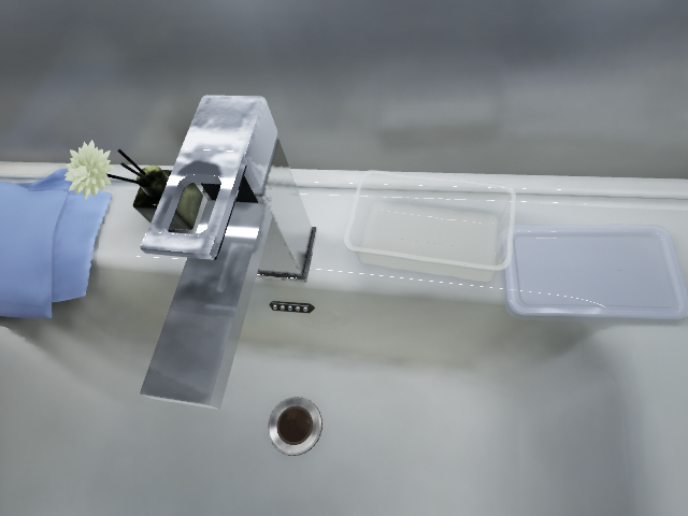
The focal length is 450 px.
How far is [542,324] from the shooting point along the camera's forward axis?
1.275 ft

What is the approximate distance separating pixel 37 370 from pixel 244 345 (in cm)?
21.0

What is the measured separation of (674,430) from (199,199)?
0.446 metres

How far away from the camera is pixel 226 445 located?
48.4 centimetres

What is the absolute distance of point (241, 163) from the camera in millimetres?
263

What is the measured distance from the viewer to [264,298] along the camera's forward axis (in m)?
0.443

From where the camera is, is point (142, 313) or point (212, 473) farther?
point (142, 313)

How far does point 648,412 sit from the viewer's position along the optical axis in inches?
12.87

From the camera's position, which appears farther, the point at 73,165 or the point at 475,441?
the point at 475,441

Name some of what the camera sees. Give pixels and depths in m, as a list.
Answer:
- black diffuser bottle (92, 167): 0.349 m
- small clear container (491, 230): 0.406 m
- chrome tap (204, 318): 0.271 m
- pale blue lid (549, 262): 0.380 m

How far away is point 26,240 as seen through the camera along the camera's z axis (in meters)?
0.455

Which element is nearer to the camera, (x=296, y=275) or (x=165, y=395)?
(x=165, y=395)

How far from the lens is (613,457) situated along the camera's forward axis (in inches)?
13.22

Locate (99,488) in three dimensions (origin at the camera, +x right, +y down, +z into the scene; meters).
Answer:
(-0.256, 0.242, 0.470)

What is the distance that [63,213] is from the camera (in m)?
0.477

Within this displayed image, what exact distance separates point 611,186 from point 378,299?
230 millimetres

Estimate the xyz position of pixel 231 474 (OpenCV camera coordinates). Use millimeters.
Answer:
(-118, 227, 469)

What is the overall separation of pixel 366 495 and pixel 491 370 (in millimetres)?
175
